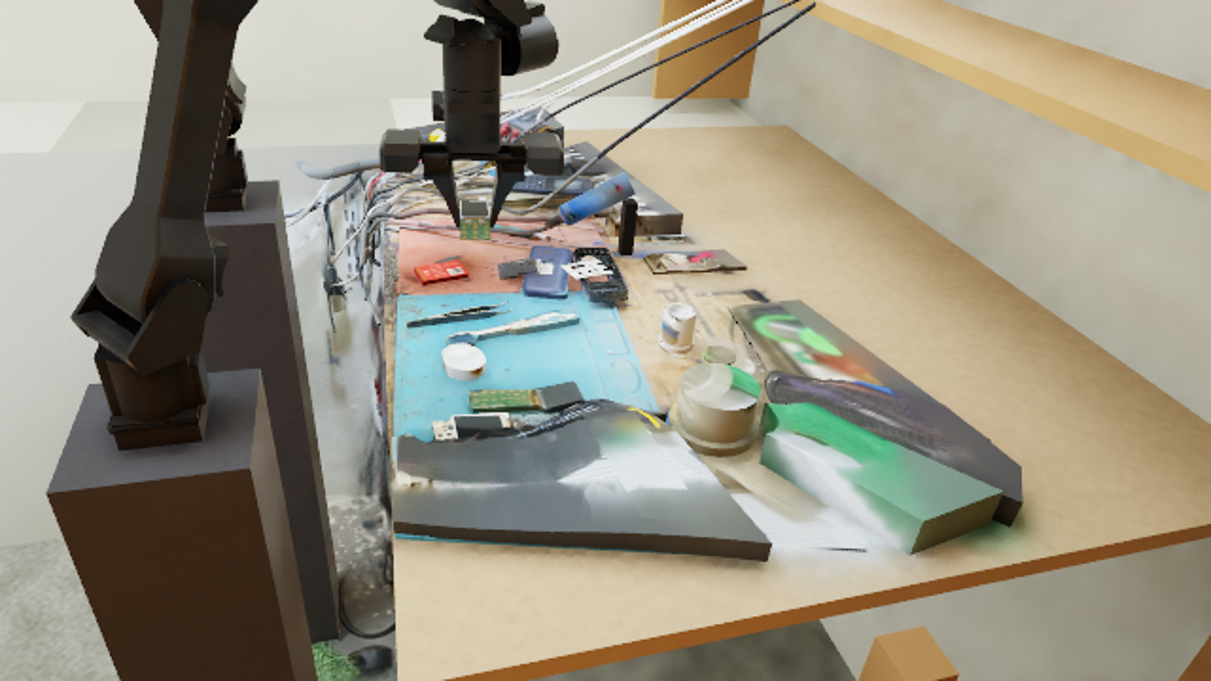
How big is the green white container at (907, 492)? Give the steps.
Real size ≈ 17.5 cm
Edge pixels: (762, 433), (973, 531)
Size in pixels = √((973 − 762)² + (531 − 433)²) = 233 px
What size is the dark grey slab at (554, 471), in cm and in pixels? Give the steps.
Real size ≈ 25.2 cm
Edge pixels: (392, 460), (720, 483)
Size in pixels = √((720 − 392)² + (483 − 460)²) = 329 px
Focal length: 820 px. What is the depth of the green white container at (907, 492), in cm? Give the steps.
Depth = focal length × real size / size in pixels = 820 × 17.5 / 233 = 61.6 cm
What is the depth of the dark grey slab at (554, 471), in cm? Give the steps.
Depth = focal length × real size / size in pixels = 820 × 25.2 / 329 = 62.8 cm
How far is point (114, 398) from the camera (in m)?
0.634
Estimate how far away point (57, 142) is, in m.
1.246
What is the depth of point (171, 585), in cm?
68.1
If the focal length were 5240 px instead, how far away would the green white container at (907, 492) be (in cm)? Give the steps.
Depth = focal length × real size / size in pixels = 5240 × 17.5 / 233 = 393.6 cm
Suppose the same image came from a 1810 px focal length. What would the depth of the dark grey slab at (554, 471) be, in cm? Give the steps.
Depth = focal length × real size / size in pixels = 1810 × 25.2 / 329 = 138.6 cm
